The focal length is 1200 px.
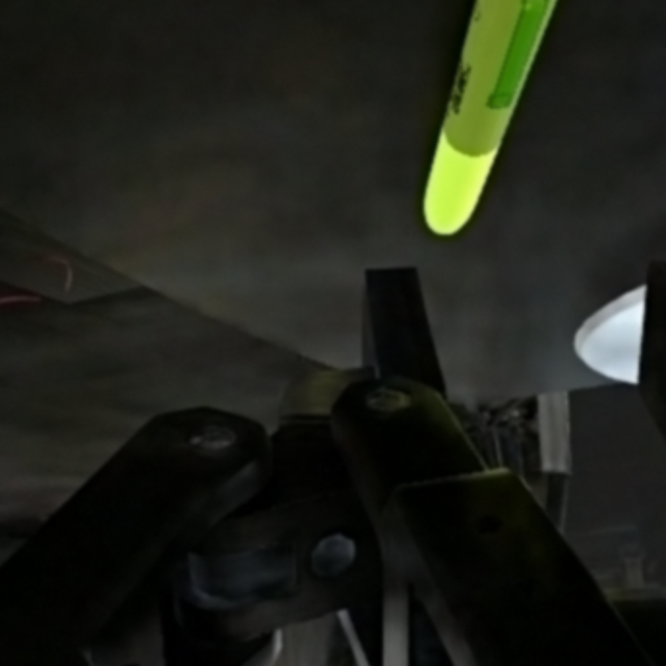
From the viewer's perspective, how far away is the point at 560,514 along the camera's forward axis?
4.003 ft

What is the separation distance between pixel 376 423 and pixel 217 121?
0.468 ft

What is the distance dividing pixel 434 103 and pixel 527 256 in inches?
4.19

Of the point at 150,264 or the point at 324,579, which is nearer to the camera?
the point at 324,579

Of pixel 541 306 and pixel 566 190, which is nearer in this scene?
pixel 566 190

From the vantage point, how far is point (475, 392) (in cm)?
51.6

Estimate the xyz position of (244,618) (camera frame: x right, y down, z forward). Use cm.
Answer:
(-0.9, 2.9, 12.3)

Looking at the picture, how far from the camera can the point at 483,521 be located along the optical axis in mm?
99

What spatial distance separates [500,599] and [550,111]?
0.179 meters

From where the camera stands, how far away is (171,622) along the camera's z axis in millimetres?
129

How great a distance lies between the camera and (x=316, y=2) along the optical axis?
0.207 m

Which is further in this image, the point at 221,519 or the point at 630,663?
the point at 221,519

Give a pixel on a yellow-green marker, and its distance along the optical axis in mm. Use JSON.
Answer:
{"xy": [481, 107], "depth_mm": 221}

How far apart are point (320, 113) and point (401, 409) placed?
0.137 metres

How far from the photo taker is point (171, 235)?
1.033 feet

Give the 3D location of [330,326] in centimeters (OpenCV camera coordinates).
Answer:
(-0.1, -0.2, 40.6)

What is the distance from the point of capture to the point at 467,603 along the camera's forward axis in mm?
89

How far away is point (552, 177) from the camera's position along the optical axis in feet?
0.942
